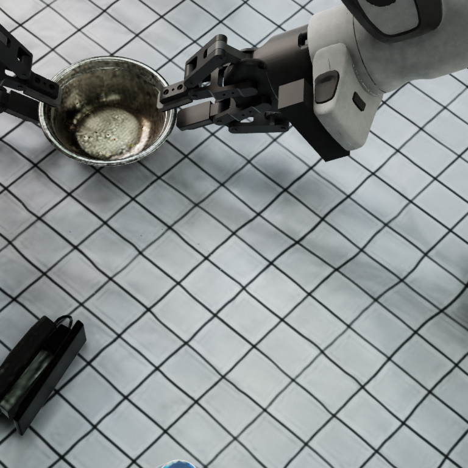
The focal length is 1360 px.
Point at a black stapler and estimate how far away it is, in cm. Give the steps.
Pixel: (39, 347)
Opposite edges: (10, 351), (57, 383)
Size in the image = √((57 − 10)² + (383 − 351)²) = 57 px
Real size ≈ 5.0 cm
Depth = focal length × real size ÷ size in the image = 1360 × 5.0 ÷ 57 = 119.3 cm
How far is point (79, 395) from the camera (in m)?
1.202
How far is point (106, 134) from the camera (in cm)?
135.4
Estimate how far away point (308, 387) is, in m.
1.216
